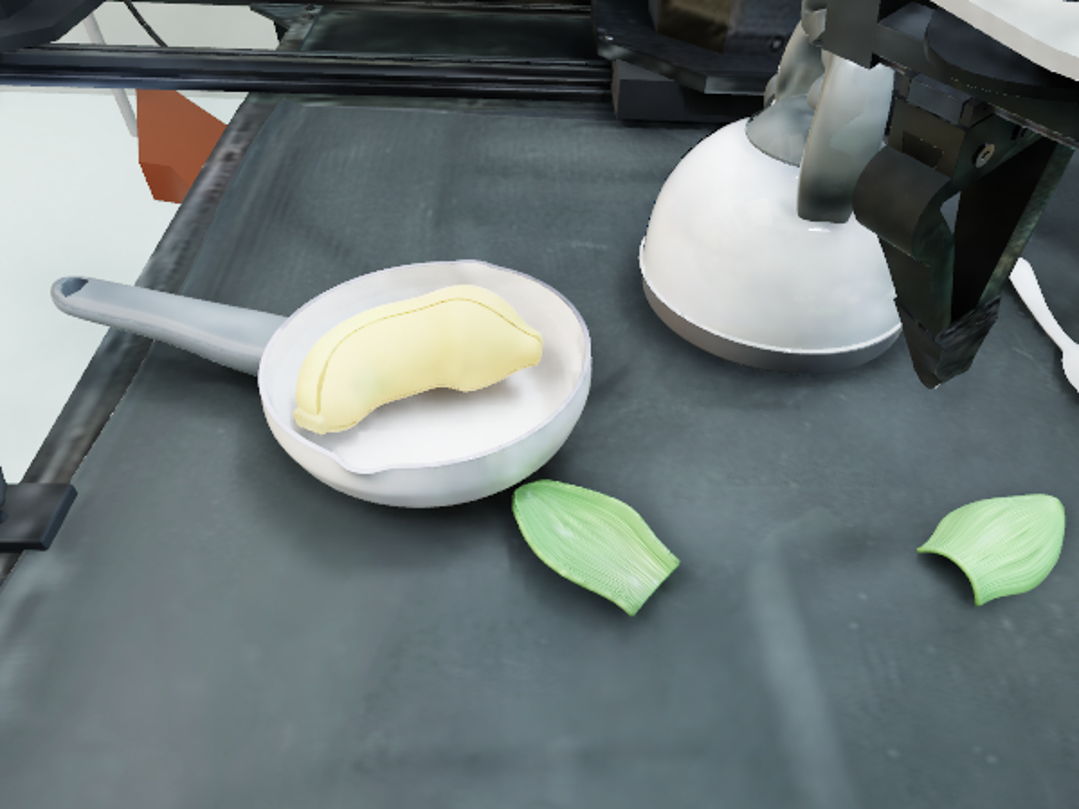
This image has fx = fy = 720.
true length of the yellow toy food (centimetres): 8.3
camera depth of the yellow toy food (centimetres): 25.2
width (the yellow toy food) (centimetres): 3.3
